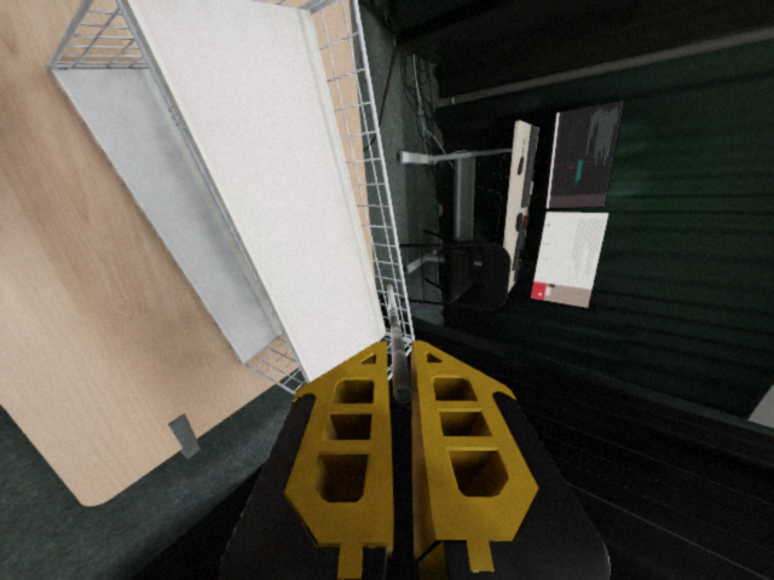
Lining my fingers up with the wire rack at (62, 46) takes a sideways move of 26.2 cm to the left.
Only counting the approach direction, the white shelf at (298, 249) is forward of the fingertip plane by 17.2 cm.
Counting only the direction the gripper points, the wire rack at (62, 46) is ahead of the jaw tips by 23.2 cm.
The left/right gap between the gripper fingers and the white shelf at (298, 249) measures 9.5 cm to the left.
